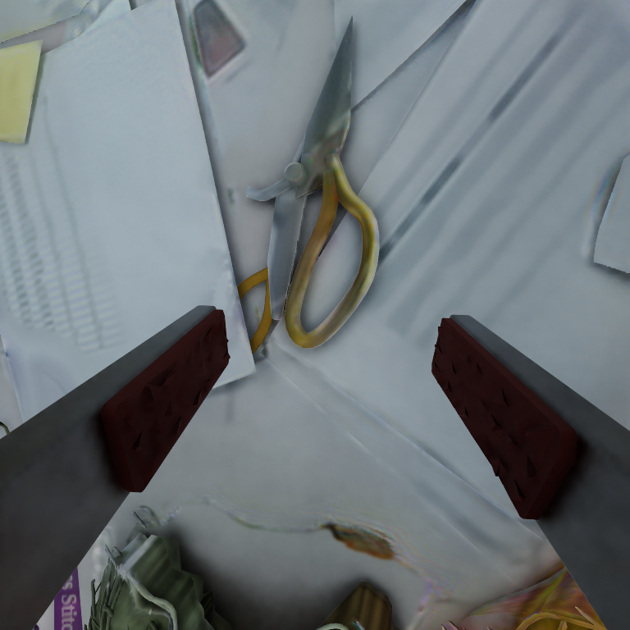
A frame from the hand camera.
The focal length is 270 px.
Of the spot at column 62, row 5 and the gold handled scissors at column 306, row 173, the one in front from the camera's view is the gold handled scissors at column 306, row 173.
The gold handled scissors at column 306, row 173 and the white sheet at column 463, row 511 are 24.2cm apart.
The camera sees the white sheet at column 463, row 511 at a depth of 17.3cm.
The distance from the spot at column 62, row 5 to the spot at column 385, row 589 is 50.1cm.
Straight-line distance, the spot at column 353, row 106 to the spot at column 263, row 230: 10.2cm.
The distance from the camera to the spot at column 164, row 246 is 20.0cm.
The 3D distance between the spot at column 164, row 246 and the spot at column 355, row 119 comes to 16.2cm.
